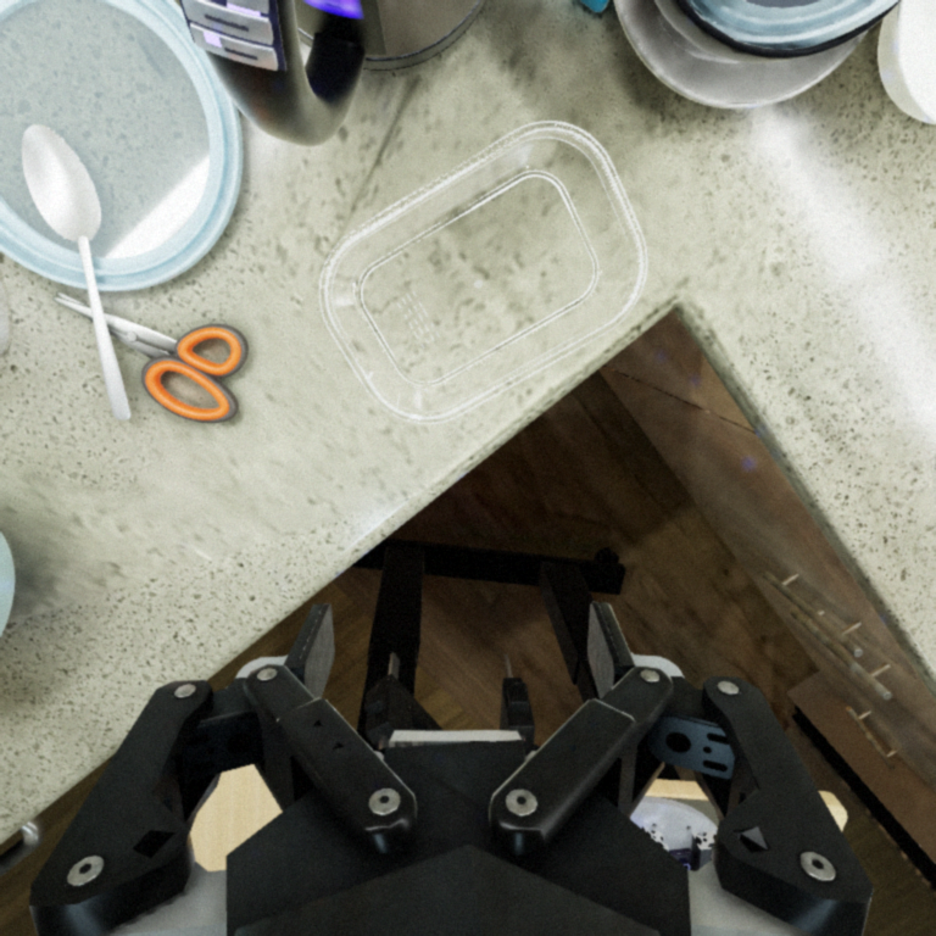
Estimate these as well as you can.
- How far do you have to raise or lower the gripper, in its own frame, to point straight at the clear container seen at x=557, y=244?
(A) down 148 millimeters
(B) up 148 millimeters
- B
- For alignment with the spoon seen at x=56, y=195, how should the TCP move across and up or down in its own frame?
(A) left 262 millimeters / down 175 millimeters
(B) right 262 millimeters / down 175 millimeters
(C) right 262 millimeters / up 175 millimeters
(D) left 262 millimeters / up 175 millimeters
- D
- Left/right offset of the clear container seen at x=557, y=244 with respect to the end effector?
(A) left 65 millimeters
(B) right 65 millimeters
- B
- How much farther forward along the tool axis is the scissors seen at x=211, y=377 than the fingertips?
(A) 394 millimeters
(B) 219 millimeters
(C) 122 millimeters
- B
